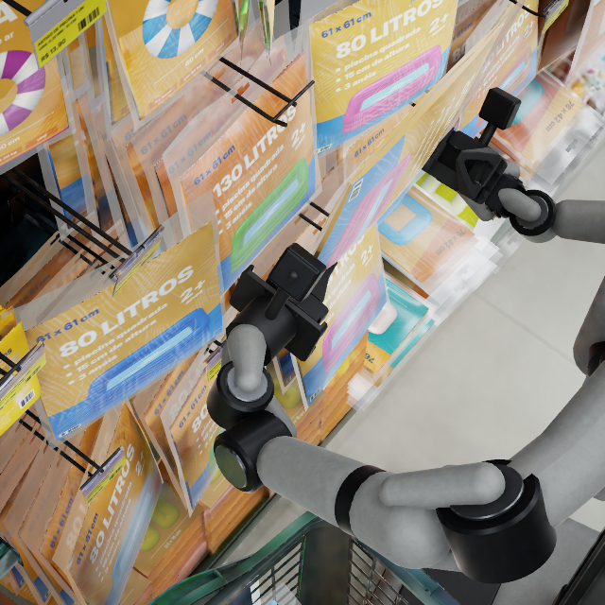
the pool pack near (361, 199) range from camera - 1.37 m
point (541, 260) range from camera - 2.99 m
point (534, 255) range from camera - 2.99 m
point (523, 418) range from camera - 2.81 m
